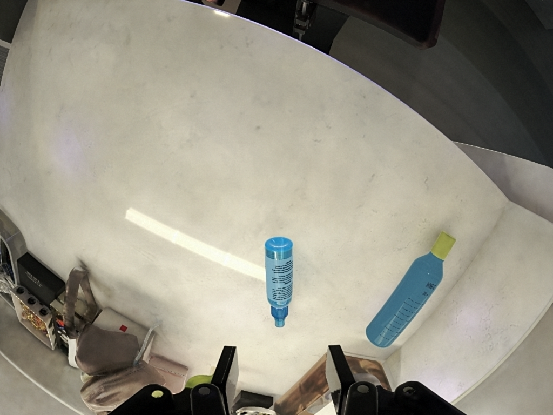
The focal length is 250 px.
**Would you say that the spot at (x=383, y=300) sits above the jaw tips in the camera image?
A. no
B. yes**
B.

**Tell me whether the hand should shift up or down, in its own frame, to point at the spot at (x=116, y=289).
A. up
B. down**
B.

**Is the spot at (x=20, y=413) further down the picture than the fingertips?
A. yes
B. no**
A.

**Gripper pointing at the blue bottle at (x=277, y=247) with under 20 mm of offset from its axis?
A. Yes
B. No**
B.

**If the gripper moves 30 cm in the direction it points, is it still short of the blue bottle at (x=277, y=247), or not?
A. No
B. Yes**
A.

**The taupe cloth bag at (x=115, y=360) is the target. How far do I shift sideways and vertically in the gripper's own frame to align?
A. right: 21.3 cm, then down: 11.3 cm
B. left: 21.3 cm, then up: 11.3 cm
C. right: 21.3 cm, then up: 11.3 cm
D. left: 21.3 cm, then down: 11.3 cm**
D.

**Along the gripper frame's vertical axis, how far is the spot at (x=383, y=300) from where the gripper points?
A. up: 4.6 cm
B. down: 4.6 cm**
B.

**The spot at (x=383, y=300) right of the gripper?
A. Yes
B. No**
A.

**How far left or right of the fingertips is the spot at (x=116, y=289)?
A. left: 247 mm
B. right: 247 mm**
A.

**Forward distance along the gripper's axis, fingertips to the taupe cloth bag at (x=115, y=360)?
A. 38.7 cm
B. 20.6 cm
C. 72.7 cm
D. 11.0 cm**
D.

